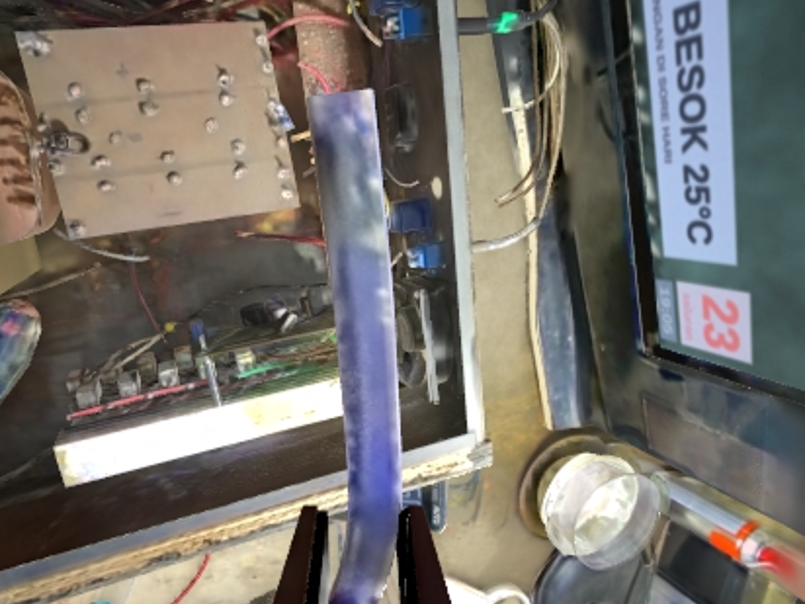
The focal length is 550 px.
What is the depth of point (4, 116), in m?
0.261
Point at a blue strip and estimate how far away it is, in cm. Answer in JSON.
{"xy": [360, 178], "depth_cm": 12.3}
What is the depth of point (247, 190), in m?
0.310
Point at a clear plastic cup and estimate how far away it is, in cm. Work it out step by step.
Location: (645, 509)
Endpoints: (572, 548), (643, 477)
Span in the image = √((643 - 572)² + (548 - 477)²) = 100 px
Physical span ≈ 10.0 cm
Distance from the camera = focal length × physical span / span in the image = 550 × 10.0 / 100 = 55.0 cm
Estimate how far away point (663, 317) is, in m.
0.400
